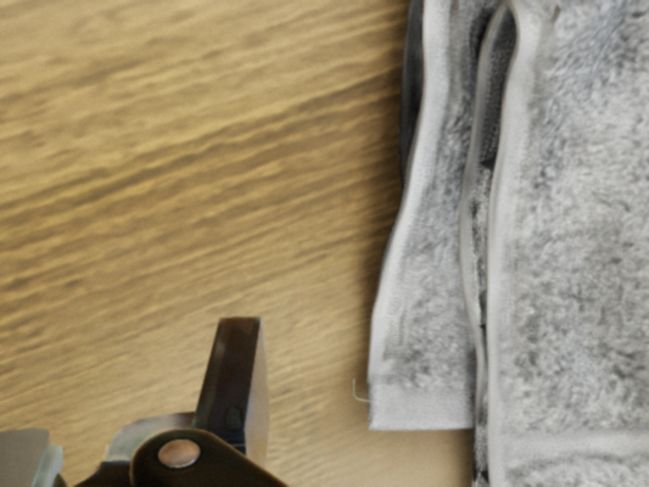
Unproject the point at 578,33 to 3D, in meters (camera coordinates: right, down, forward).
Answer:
(0.054, -0.045, 0.200)

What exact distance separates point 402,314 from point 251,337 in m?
0.109

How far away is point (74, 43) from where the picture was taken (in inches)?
8.28

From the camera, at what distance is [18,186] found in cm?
21.8

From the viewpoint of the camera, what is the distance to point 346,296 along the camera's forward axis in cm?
25.0

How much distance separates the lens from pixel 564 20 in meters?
0.197

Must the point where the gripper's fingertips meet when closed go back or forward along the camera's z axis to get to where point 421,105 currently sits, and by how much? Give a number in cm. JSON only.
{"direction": "forward", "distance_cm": 4.7}

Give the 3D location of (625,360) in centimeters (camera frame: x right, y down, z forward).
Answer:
(8.2, 3.2, 25.5)

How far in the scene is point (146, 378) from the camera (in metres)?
0.243

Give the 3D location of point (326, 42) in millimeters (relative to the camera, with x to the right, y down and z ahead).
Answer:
(1, -48, 225)

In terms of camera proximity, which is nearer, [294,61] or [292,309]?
[294,61]

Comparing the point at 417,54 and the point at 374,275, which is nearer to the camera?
the point at 417,54

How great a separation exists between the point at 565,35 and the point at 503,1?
1.5 cm

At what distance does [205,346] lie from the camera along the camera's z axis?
24.4 centimetres

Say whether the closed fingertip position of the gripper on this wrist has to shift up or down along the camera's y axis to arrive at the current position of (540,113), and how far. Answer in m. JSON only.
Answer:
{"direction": "up", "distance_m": 0.045}

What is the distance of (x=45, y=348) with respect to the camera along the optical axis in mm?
233

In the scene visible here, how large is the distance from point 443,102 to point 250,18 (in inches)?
1.93

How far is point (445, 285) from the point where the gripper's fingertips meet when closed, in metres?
0.078

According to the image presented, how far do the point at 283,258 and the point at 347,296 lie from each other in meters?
0.021

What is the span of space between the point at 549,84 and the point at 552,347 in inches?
3.07

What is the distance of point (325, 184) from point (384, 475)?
9.2 cm

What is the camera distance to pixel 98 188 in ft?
0.731

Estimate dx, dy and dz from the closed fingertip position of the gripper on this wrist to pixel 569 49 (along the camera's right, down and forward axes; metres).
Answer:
(0.020, -0.057, 0.031)

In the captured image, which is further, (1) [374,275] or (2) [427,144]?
(1) [374,275]

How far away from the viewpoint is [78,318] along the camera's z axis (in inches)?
9.17
